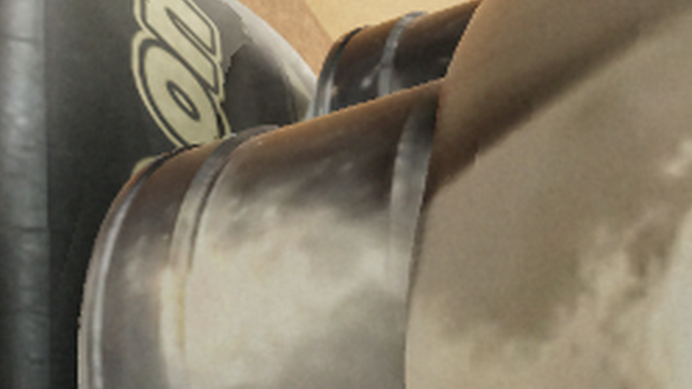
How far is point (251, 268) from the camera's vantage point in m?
0.179

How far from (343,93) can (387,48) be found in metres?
0.016

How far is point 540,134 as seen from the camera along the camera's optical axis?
0.161 metres

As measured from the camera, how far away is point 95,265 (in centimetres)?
19.5

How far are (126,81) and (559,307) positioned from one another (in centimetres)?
14.9

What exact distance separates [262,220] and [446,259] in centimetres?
3.8

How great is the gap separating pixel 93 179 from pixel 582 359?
13.7 cm

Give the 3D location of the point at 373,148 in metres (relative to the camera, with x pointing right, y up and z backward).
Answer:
(0.004, 0.007, -0.182)

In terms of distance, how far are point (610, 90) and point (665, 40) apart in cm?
1.1

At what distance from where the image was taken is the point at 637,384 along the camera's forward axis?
5.23 inches

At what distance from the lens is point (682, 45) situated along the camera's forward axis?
0.528 ft

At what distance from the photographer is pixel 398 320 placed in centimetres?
16.4

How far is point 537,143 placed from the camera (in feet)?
0.524

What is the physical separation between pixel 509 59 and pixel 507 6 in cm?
2.0

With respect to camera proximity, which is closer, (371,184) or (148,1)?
(371,184)

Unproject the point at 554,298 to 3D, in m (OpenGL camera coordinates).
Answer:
(0.026, -0.013, -0.143)

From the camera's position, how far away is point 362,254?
0.170 metres

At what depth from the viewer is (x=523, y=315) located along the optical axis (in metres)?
0.144

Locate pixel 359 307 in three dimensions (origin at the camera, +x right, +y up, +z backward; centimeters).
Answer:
(0.2, -1.7, -16.7)
